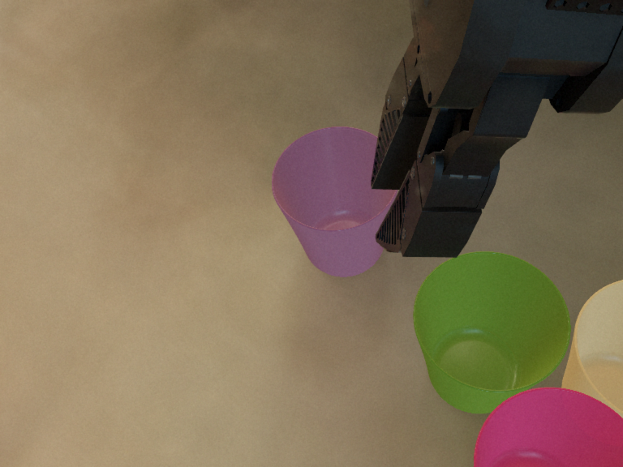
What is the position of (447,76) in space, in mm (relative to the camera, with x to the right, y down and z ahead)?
(37, -43, 171)

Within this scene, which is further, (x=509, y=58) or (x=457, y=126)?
(x=457, y=126)

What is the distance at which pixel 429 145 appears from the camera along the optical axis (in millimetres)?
237

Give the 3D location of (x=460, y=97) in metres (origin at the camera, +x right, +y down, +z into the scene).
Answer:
(0.042, -0.039, 0.178)

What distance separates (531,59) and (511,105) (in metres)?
0.028

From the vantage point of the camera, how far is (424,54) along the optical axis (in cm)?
19.3

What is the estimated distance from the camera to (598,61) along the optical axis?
0.547 ft

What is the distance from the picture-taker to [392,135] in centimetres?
29.3

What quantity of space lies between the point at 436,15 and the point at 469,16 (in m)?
0.028

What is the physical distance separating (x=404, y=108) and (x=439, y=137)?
4.3cm

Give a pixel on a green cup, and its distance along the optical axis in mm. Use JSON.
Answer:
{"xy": [466, 347], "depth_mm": 398}

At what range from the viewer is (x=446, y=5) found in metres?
0.173

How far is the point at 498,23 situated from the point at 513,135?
5.3cm

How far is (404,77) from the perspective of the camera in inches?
10.77

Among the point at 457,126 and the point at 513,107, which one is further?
the point at 457,126

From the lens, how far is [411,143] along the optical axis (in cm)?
29.5

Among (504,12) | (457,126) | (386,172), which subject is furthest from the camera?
(386,172)

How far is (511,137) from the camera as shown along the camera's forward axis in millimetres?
202
